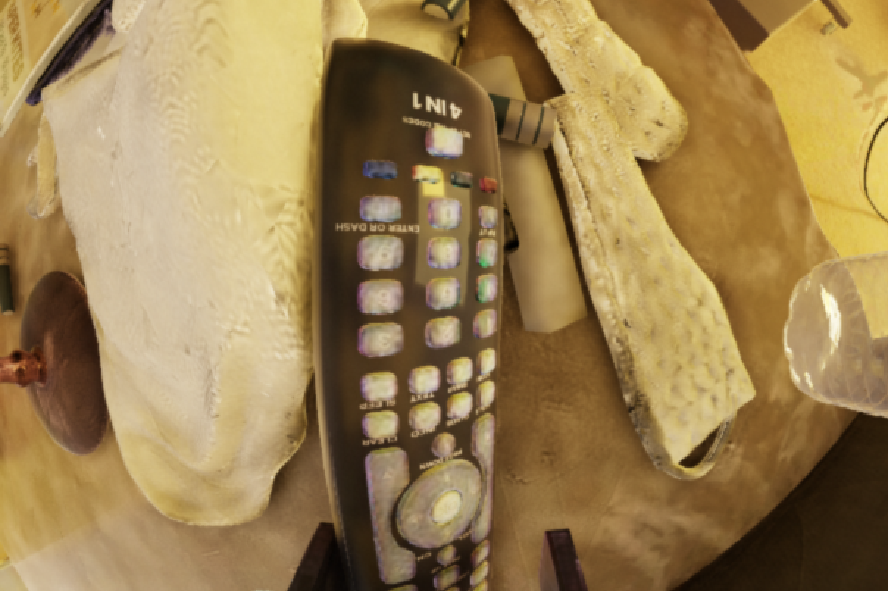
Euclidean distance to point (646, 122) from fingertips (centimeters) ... 15.1
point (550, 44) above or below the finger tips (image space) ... above
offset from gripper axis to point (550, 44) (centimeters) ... 3.6 to the right, then 15.2 up
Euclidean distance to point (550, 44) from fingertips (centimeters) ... 16.7
